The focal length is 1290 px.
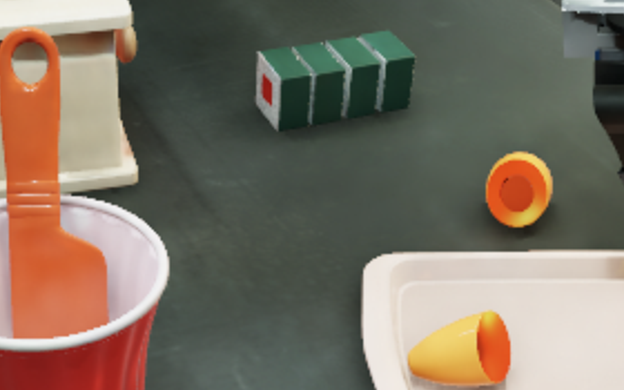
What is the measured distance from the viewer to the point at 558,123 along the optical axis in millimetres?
827

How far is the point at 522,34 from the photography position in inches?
36.61

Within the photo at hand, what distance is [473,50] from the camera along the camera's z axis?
906mm

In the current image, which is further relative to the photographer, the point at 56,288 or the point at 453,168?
the point at 453,168

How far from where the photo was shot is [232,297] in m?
0.663

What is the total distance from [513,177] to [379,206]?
0.077 metres

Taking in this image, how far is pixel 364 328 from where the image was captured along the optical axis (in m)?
0.628

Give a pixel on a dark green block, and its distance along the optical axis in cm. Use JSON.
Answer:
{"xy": [293, 99], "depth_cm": 79.1}

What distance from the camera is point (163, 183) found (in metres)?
0.748

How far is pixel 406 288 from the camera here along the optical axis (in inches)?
26.46

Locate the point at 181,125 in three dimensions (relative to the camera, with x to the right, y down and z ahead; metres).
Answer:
(-0.081, -0.043, 0.803)

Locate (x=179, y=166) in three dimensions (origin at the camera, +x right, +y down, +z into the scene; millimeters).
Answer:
(-79, -17, 764)

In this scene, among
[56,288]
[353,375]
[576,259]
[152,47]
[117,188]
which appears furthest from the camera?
[152,47]

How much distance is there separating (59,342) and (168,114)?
37.1cm

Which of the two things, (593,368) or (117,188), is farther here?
(117,188)

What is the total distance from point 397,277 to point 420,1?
0.353m

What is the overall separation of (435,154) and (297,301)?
0.171m

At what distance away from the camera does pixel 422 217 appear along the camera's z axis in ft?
2.403
